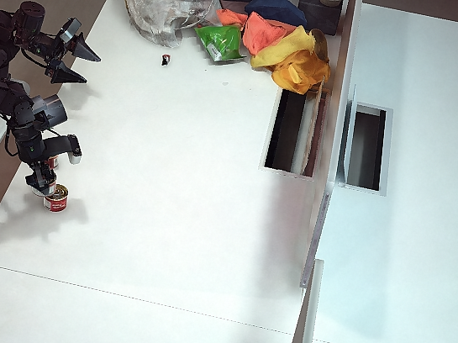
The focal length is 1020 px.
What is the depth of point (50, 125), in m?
2.13
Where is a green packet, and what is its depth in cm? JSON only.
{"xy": [227, 44], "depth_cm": 278.8}
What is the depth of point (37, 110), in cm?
210.6
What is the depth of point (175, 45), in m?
2.84
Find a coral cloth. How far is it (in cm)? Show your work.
Location: (255, 39)
Edge pixels: (246, 47), (258, 14)
Size in pixels = sqrt((258 - 246)**2 + (47 - 14)**2) = 35 px
Physical size ~ 9.5 cm
Depth = focal length * physical size / size in pixels = 1020 * 9.5 / 35 = 276.9 cm
